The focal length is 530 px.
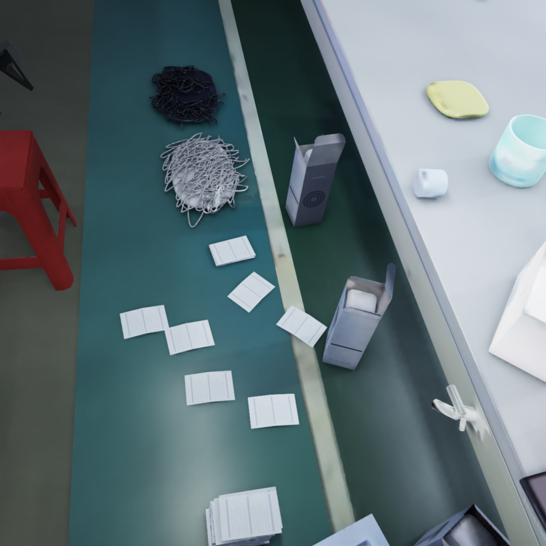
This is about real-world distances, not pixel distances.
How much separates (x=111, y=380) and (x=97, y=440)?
0.107m

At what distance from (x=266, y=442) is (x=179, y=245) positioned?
458mm

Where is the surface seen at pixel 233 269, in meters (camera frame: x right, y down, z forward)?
(-0.083, -0.008, 1.113)

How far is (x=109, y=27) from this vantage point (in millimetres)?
1601

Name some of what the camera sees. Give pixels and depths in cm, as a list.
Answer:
- box (345, 335): 91.7 cm
- white leaflet (221, 381): 95.7 cm
- turquoise cup (522, 166): 59.9 cm
- white printed paper (253, 506): 76.7 cm

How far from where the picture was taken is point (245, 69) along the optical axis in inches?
60.87

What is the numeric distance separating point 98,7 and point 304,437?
1464 millimetres

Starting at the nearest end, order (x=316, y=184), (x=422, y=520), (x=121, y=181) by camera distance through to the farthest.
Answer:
1. (x=422, y=520)
2. (x=316, y=184)
3. (x=121, y=181)

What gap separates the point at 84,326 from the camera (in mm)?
998

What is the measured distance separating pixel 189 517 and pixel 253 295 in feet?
1.395

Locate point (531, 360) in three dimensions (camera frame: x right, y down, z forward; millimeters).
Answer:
(224, 76, 461)

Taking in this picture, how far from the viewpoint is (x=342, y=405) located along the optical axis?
3.152 feet

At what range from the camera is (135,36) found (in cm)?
158.5

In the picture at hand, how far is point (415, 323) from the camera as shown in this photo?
1082 millimetres

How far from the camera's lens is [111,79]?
57.10 inches

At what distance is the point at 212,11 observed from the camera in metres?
1.718

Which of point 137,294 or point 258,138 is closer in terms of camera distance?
point 137,294

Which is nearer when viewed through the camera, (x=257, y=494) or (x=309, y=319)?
(x=257, y=494)
